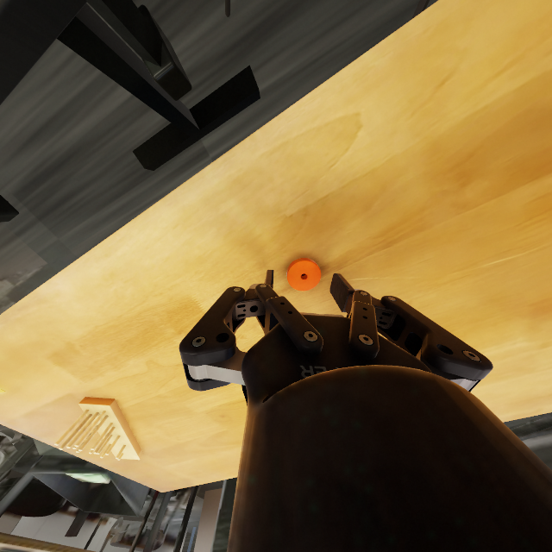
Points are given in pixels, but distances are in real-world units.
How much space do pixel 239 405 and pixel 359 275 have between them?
0.999ft

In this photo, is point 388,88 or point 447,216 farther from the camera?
point 447,216

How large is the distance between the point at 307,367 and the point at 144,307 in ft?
0.738

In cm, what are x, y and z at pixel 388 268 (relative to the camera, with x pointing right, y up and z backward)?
(12.4, 0.8, -17.9)

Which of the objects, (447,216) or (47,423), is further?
(47,423)

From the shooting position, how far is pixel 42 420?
319 millimetres

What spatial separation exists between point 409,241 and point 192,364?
21.1 centimetres

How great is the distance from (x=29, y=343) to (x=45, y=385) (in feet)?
0.340

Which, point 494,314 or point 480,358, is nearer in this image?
point 480,358

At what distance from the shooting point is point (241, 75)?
1.963 feet

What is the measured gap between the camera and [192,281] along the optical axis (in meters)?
0.188

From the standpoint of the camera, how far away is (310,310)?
204 mm

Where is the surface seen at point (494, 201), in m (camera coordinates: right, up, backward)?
(0.203, 0.069, -0.151)

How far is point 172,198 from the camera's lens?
0.498 ft

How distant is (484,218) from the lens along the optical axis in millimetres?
157

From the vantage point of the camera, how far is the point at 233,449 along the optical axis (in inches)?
14.41

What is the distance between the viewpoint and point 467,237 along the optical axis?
0.165 metres
